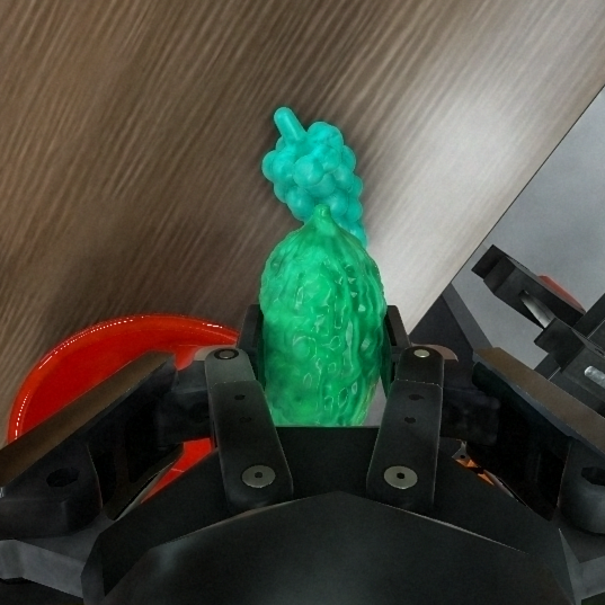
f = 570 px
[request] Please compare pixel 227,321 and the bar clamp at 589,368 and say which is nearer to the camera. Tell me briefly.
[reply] The bar clamp at 589,368 is closest.
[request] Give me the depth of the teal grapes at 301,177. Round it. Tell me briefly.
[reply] Close to 0.24 m.
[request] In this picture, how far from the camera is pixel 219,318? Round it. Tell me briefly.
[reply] 0.31 m.
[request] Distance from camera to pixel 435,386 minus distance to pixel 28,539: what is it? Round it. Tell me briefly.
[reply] Pixel 435,386 sits 0.02 m further back.
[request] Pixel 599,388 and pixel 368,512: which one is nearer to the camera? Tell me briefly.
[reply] Pixel 368,512, I think.
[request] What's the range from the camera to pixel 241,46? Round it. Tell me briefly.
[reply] I'd estimate 0.26 m.
